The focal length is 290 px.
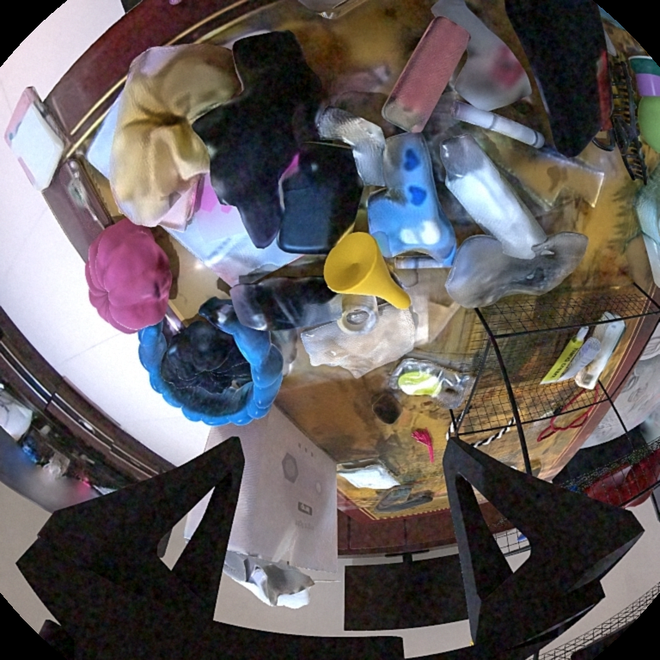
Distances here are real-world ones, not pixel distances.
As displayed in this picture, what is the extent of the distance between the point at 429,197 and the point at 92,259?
0.921 feet

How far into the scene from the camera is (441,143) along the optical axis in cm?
16.2

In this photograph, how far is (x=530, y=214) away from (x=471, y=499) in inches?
8.53

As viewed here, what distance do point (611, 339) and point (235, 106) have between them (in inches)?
17.51

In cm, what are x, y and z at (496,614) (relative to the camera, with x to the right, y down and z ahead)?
(4.6, 7.9, 4.3)

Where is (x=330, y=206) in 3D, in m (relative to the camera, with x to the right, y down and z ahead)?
(0.000, -0.085, 0.188)

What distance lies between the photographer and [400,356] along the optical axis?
316mm

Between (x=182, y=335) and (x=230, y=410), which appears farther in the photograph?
(x=230, y=410)

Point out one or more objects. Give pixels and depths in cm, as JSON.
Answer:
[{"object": "slim white tube", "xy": [487, 118], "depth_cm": 14.2}, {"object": "golden crumpled fabric", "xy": [163, 142], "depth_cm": 13.4}, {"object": "white pack", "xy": [372, 479], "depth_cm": 52.6}, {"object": "pink ribbed ball", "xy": [137, 265], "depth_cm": 20.7}]

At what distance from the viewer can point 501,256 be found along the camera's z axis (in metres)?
0.20

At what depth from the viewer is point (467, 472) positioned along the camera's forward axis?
0.264ft

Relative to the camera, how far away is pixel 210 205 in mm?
204

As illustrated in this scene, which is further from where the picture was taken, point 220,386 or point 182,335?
point 220,386

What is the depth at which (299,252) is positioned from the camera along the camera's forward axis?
209mm

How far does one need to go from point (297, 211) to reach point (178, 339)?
19.4 cm

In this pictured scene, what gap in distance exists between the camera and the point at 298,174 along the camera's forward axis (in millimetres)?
167

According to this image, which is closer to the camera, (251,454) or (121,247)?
(121,247)

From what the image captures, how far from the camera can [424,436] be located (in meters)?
0.44
